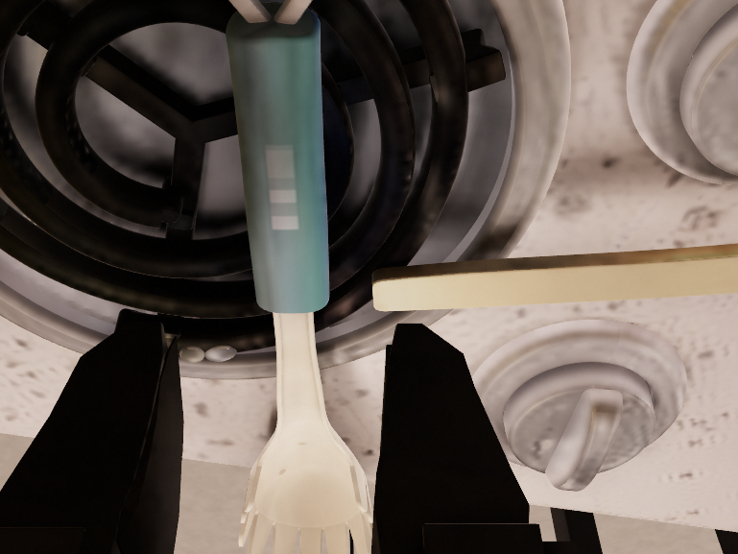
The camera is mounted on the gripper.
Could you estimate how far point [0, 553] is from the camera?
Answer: That's 100 millimeters.
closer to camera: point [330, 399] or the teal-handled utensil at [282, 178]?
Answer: The teal-handled utensil at [282, 178] sits closer.
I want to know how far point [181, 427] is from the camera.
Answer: The depth is 140 millimeters.
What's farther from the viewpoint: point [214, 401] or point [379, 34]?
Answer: point [214, 401]
